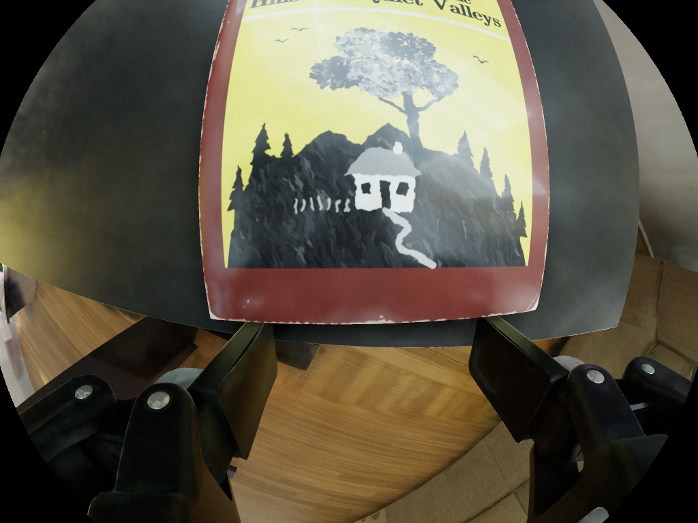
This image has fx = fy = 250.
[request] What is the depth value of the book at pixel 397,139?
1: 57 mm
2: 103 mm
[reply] 1
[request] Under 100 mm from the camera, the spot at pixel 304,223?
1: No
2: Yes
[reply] 2
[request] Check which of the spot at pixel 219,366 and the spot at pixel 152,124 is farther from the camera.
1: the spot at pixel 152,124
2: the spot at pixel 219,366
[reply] 1
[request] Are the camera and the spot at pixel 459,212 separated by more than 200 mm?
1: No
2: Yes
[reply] 1
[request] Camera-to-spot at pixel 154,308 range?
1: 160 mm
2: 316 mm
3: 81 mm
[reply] 3
